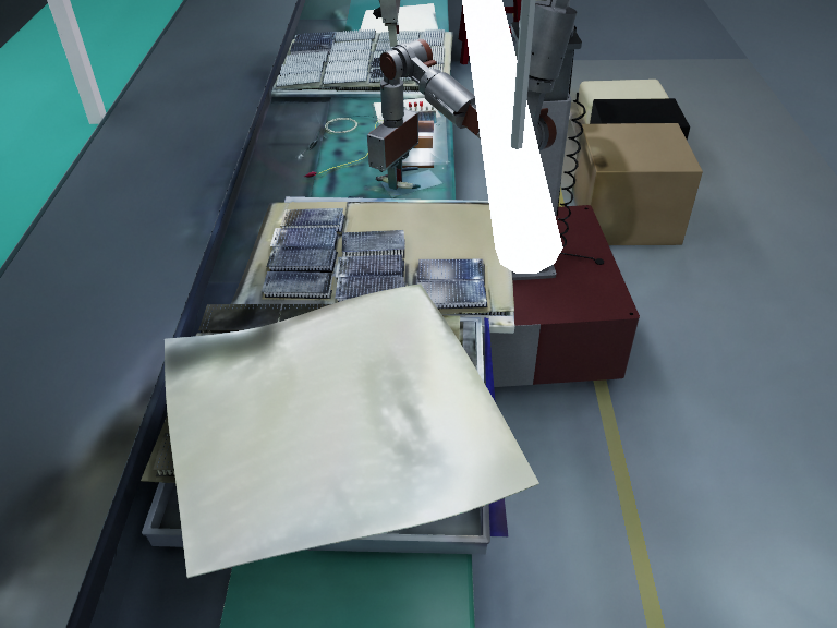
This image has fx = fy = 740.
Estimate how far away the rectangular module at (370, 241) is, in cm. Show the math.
True size: about 13.3 cm
Edges: (342, 243), (404, 240)
Apparent size = sqrt((404 - 342)^2 + (243 - 240)^2) = 62 px
Depth = focal length * true size / apparent size = 740 * 13.3 / 62 = 158.7 cm
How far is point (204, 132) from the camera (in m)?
2.031
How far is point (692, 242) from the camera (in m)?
2.894
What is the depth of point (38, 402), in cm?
131.4
